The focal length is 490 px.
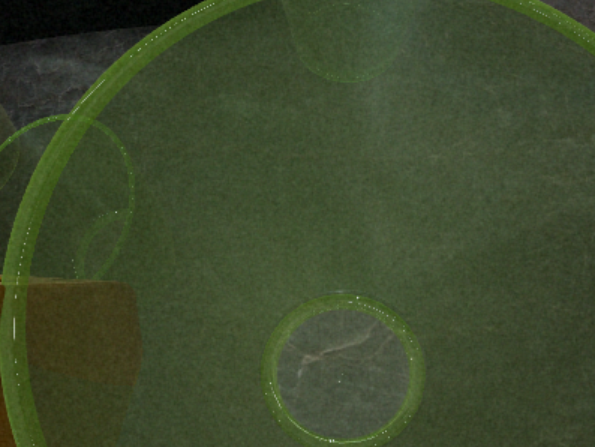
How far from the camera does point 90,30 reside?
0.822ft

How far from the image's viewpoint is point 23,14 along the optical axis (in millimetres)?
231

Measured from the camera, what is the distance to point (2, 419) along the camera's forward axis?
1.59 inches

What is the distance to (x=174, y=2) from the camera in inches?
9.14

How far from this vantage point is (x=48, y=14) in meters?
0.233

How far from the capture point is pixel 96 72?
0.889 feet

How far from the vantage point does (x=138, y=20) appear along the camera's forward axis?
0.245 meters

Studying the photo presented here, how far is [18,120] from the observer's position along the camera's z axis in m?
0.265
